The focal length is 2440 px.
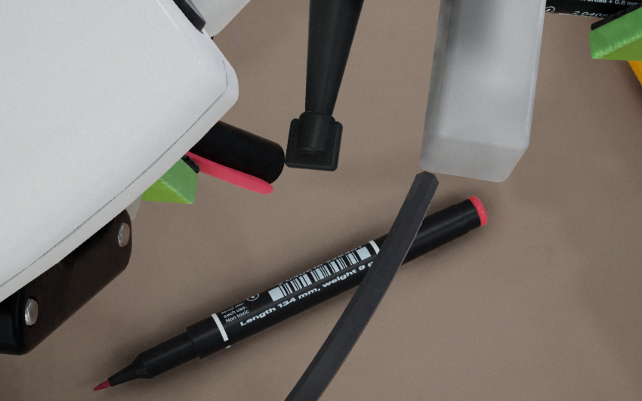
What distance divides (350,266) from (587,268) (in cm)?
7.3

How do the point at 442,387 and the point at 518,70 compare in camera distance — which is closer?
the point at 518,70

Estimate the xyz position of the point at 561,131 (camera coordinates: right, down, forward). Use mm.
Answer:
(72, -21, 732)

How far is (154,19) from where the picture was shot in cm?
33.0

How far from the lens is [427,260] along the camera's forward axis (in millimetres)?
720

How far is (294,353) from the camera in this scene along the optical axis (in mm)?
712

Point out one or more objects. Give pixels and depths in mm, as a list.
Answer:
- marker (178,347): 700 mm

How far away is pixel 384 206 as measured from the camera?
2.372ft

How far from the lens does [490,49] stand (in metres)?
0.369

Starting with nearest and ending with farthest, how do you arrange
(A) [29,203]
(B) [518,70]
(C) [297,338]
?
(A) [29,203] → (B) [518,70] → (C) [297,338]

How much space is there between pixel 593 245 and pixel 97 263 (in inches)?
10.85

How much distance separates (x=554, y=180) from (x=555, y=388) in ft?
0.205

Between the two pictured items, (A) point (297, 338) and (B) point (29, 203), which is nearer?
(B) point (29, 203)

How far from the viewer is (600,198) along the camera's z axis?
0.728 metres

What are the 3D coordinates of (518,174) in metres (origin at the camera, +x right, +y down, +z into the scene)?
(0.059, -0.008, 0.728)

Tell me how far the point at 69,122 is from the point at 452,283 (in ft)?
1.307

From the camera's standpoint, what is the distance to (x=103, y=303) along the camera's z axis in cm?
71.1

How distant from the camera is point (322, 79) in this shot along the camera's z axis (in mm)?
386
